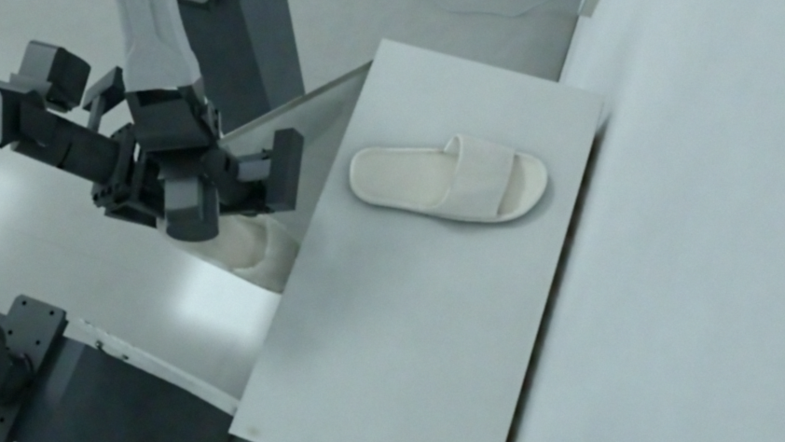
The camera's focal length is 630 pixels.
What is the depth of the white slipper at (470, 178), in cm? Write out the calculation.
True size ≈ 24.9 cm
Edge pixels: (353, 156), (542, 193)
Apparent size = sqrt((542 - 353)^2 + (193 - 156)^2) = 193 px
Distance = focal length * true size / apparent size = 630 * 24.9 / 193 = 81.3 cm
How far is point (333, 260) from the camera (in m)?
0.828
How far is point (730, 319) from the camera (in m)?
0.330
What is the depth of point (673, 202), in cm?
48.2
